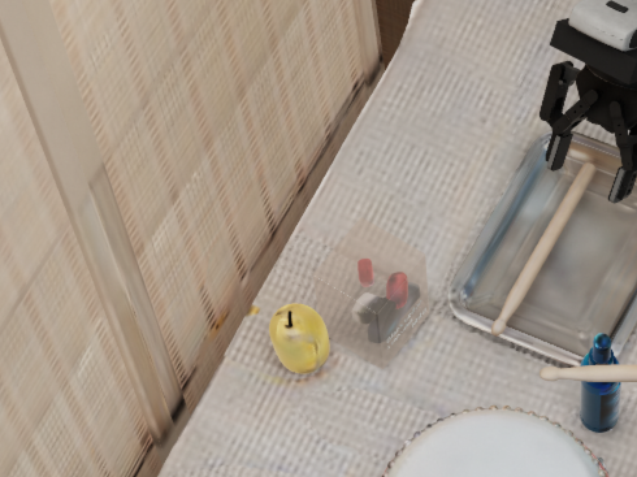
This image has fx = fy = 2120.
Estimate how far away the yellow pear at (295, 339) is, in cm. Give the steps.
Actual size ~ 5.5 cm
Edge pixels: (274, 348), (326, 328)
Size in pixels = sqrt((326 - 274)**2 + (348 - 328)**2) = 56 px
Distance = focal length * actual size / size in pixels = 2120 * 5.5 / 56 = 208.2 cm
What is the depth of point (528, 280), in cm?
215.7
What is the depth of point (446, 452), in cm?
195.2
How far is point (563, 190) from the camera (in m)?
2.242
